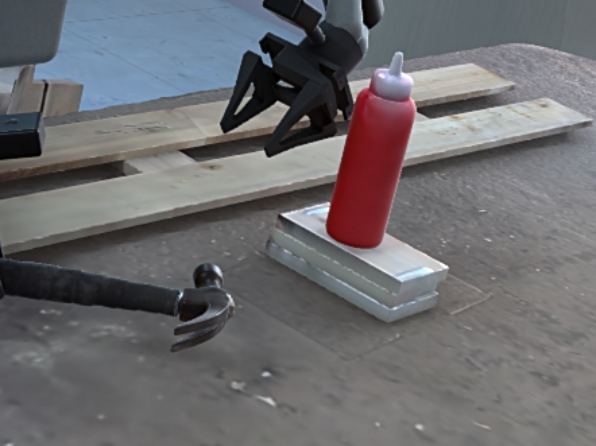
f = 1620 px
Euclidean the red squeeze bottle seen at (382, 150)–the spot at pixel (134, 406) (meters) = 0.37
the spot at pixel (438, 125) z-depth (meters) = 1.98
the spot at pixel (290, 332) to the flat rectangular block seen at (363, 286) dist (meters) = 0.10
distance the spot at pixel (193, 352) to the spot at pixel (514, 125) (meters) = 0.81
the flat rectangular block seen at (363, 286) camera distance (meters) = 1.51
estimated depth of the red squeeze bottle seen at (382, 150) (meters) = 1.48
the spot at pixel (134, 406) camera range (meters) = 1.26
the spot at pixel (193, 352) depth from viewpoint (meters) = 1.36
